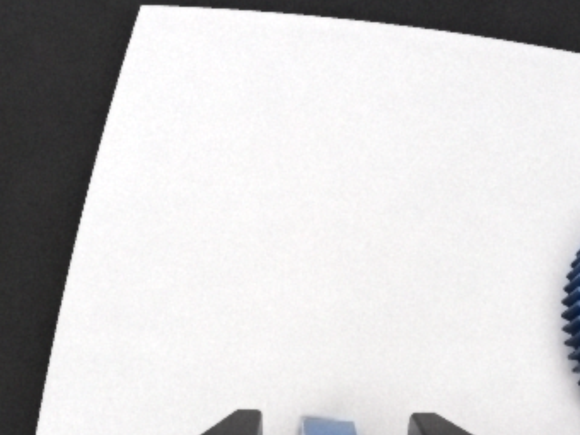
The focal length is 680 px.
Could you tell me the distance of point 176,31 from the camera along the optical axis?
0.573ft

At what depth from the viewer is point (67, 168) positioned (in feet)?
0.543

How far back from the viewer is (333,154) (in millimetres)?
159

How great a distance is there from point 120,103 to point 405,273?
0.267 feet

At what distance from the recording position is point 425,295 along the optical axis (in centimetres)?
14.5

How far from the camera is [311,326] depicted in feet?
0.467

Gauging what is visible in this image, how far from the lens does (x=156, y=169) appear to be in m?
0.158

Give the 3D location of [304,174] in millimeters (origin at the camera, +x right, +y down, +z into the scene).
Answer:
(3, -10, 157)

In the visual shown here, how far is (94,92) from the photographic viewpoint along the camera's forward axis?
0.175 m

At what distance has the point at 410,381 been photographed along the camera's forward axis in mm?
137

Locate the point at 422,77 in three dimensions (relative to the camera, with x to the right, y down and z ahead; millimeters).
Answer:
(34, -36, 169)

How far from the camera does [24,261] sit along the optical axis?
0.509 ft

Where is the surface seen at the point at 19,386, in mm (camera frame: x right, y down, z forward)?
(-62, 38, 143)
